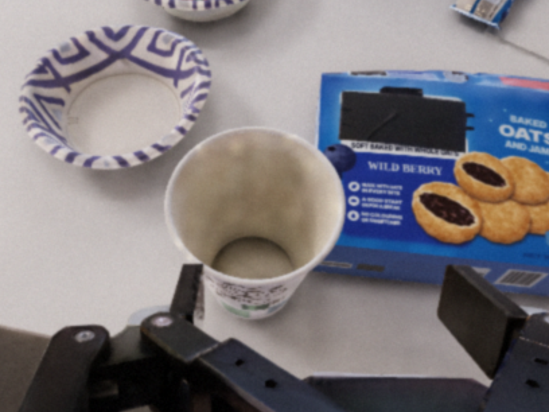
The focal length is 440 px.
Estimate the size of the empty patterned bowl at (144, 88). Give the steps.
Physical span ~ 14.9 cm
Edges: (18, 96), (206, 96)
Span in pixels = 206 - 18 = 188 px
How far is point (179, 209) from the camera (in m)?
0.232
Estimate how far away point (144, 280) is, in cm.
32.3
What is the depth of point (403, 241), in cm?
28.1
